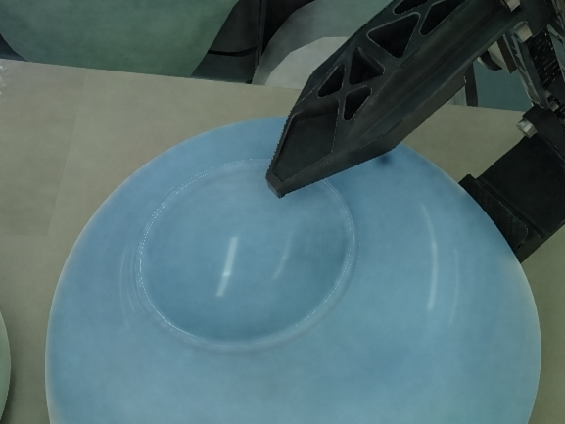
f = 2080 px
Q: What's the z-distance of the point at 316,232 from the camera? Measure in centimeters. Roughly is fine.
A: About 51 centimeters.
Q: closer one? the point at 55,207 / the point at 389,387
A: The point at 389,387.
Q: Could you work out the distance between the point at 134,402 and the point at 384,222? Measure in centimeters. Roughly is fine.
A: About 8 centimeters.
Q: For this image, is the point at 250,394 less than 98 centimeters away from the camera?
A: Yes.
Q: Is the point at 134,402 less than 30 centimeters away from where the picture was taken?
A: No.
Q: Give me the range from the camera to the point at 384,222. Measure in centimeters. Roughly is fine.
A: About 52 centimeters.
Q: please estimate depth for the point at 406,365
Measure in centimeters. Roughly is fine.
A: About 50 centimeters.
